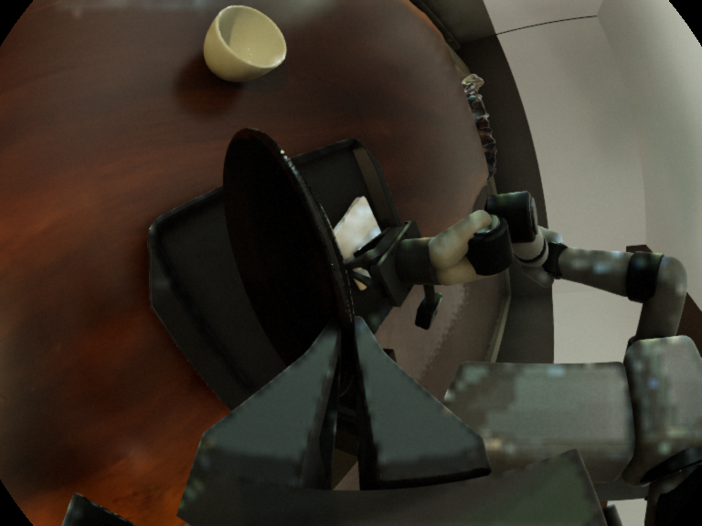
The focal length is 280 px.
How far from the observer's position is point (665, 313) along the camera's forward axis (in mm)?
234

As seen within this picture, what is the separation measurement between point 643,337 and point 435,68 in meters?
1.27

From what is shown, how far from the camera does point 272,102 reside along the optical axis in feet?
1.13

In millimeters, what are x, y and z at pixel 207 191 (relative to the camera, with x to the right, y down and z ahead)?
(-154, -77, 272)

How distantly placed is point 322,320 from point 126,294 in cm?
19.4

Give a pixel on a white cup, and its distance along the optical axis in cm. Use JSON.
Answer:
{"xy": [259, 48], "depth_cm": 28.8}

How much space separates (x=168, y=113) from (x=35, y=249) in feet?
0.63

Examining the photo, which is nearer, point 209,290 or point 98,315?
point 98,315

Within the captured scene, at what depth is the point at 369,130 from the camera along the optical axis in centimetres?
53.6

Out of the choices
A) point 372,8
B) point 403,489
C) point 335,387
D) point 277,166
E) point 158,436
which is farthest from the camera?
point 372,8

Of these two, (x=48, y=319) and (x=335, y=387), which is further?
(x=48, y=319)

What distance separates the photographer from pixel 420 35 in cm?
99.2

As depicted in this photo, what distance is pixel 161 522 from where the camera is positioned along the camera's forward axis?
6.48 inches

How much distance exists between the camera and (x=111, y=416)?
0.17m

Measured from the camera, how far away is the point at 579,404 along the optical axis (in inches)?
9.62

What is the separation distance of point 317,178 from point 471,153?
119.5 cm

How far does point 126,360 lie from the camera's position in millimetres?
191

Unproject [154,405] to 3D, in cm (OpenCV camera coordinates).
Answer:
(-18.9, 13.7, 20.3)
